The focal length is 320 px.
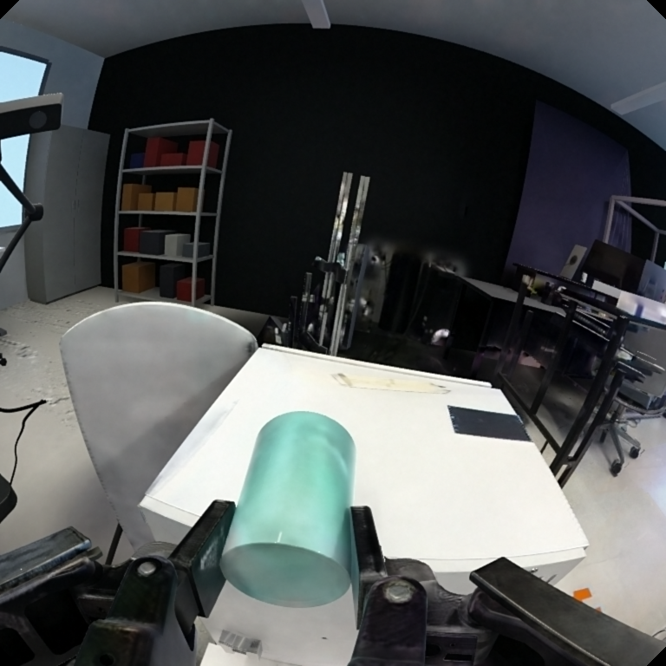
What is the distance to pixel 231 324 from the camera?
0.352 meters

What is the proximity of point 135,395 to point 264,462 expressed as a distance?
1.059 feet

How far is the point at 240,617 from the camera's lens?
7.56 inches

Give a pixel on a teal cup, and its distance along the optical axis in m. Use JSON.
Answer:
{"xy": [288, 553], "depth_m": 0.069}

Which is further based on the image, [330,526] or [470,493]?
[470,493]

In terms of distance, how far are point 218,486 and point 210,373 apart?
21.2 centimetres

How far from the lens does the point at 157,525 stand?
145 millimetres

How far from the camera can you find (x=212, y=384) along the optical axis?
37.1cm

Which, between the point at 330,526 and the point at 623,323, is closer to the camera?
the point at 330,526

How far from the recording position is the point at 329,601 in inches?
2.89

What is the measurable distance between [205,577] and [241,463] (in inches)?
5.53

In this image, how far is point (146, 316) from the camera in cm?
30.8

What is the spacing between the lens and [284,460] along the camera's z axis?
0.327ft

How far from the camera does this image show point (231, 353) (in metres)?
0.365

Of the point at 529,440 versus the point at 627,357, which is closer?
the point at 529,440

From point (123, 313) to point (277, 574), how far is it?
32.5 cm

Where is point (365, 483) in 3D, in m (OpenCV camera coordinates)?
(0.022, 0.102, 0.196)

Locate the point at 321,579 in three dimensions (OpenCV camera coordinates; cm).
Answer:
(-0.3, 7.1, 7.1)
